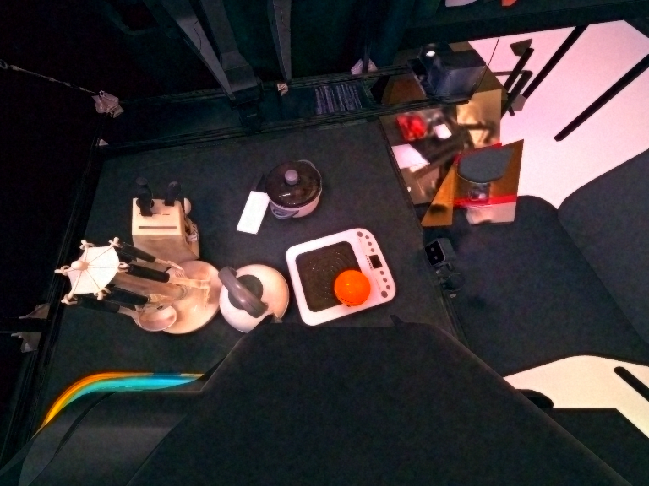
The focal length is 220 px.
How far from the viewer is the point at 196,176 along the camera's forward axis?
21.77 inches

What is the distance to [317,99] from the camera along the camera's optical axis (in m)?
0.66

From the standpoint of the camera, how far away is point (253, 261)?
18.26 inches

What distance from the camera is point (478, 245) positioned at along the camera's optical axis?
0.71 metres

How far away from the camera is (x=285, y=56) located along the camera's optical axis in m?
0.20

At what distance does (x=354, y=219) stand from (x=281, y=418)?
488mm

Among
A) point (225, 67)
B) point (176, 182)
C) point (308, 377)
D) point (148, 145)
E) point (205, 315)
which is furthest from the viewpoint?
point (148, 145)

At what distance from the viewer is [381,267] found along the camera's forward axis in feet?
1.41

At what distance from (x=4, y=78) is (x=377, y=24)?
0.82m

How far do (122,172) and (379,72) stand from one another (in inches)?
30.25

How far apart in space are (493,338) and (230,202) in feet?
2.52

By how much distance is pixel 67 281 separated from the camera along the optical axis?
44.8 cm

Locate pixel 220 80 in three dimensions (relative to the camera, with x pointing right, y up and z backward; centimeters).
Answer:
(-8.9, 13.9, -19.0)

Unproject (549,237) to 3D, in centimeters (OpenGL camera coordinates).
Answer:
(72.5, 1.8, -71.7)

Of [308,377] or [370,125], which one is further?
[370,125]

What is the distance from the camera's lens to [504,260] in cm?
68.6

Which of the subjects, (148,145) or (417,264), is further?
(148,145)
